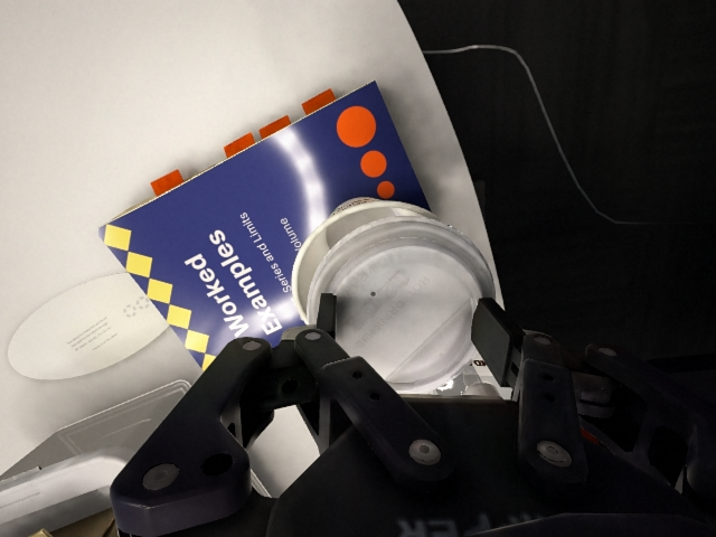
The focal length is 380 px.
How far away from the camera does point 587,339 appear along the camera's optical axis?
1254 millimetres

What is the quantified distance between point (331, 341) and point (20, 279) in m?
0.384

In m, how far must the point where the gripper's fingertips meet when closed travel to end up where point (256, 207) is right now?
0.166

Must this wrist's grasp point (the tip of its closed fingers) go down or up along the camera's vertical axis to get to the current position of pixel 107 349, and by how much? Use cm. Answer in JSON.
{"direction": "down", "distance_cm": 6.1}

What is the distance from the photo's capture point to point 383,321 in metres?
0.164

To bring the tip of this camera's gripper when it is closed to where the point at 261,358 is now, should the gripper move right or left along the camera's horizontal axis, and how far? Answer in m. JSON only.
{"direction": "left", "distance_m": 0.049}

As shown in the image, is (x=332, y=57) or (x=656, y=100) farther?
(x=656, y=100)

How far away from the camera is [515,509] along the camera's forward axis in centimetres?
6.8

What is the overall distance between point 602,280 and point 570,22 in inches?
28.93

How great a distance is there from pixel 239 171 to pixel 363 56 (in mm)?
134

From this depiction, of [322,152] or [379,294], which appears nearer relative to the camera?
[379,294]

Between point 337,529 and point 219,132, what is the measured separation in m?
0.315

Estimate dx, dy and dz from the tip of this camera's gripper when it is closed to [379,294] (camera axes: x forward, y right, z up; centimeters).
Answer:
(-1.3, -1.2, 0.8)

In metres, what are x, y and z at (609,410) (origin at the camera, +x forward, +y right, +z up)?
(0.119, 0.080, -0.045)

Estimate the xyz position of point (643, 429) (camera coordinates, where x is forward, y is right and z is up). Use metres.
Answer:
(0.104, 0.079, -0.044)

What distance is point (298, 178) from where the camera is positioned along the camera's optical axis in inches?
11.13

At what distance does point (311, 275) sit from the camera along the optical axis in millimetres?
225

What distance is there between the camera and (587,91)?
39.08 inches

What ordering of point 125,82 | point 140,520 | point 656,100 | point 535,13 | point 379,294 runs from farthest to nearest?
point 656,100
point 535,13
point 125,82
point 379,294
point 140,520

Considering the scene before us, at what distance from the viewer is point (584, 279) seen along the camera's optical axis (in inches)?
46.38

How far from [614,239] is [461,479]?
51.68 inches

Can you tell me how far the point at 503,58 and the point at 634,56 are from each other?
0.341 m

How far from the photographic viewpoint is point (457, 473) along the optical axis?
0.243 ft

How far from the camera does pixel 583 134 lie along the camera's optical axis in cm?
103.0

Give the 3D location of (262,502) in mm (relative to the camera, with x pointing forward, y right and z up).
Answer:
(74, -19, -46)

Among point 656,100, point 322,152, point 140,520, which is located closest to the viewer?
point 140,520

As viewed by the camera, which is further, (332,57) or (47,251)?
(47,251)
